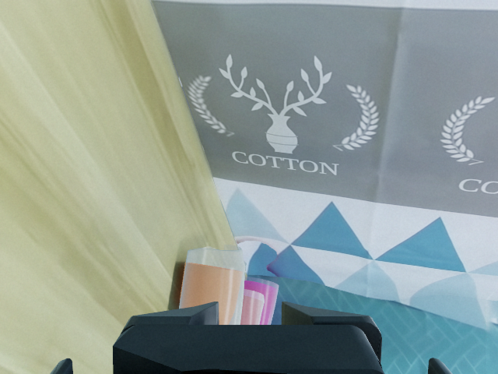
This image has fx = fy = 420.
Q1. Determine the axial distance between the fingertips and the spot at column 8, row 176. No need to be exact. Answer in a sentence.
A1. For the fingertips to be even with the spot at column 8, row 176, the arm must advance 10 cm.

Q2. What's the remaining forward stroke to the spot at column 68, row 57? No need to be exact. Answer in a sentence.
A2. To be level with the spot at column 68, row 57, the gripper must still advance 17 cm.

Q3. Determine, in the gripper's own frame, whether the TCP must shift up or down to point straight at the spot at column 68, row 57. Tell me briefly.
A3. Go up.

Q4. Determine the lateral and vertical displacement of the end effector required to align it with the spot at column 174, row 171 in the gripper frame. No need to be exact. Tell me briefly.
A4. Shift 10 cm left and 2 cm up.

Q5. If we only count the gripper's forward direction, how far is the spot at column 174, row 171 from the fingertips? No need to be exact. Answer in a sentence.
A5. Only counting the approach direction, the spot at column 174, row 171 is forward of the fingertip plane by 36 cm.

